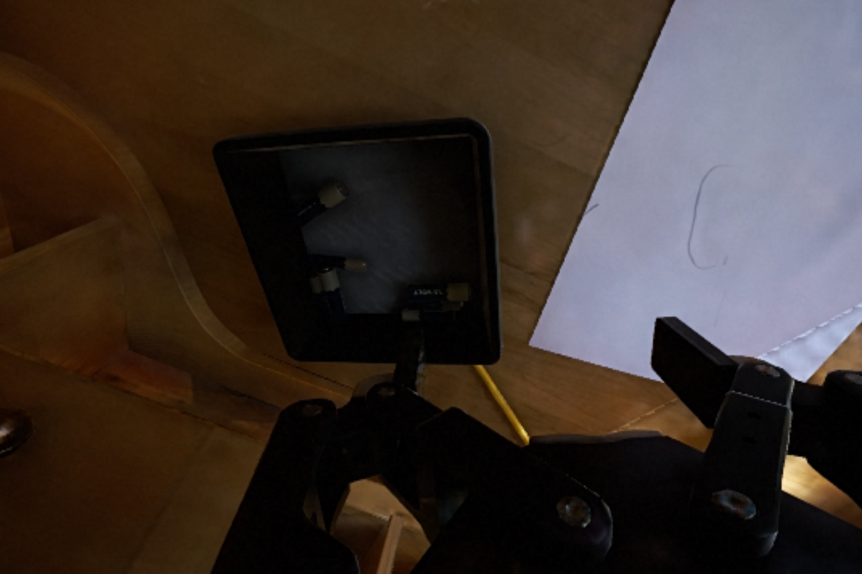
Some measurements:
the black tray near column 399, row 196 lateral offset from the fingertips:
left by 0.069m
the battery near column 304, row 216 lateral offset from the fingertips:
left by 0.138m
pixel column 423, row 161 lateral offset from the fingertips:
left by 0.050m
pixel column 766, row 140 lateral offset from the fingertips:
right by 0.158m
claw tip to the pencil distance:
0.256m
vertical aim offset for the battery near column 304, row 216, gripper frame:
up by 0.022m
the battery near column 304, row 216 depth estimate:
0.300m
TCP vertical move in camera frame for the black tray:
up
